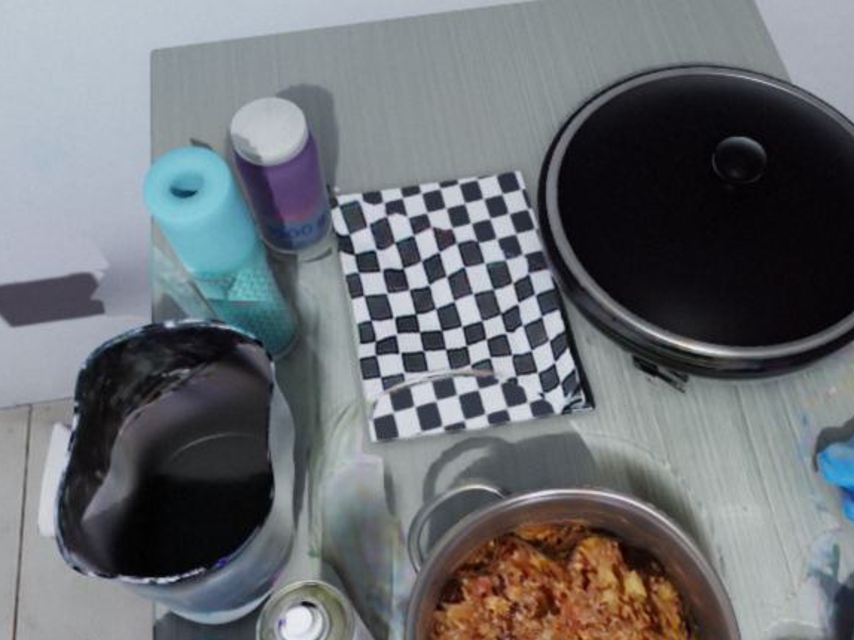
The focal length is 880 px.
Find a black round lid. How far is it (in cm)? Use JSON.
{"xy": [683, 247], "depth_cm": 82.8}
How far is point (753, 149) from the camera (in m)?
0.84
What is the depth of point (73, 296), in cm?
155.0
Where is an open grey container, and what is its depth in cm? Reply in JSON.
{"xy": [145, 506], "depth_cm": 79.3}
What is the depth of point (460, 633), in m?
0.72
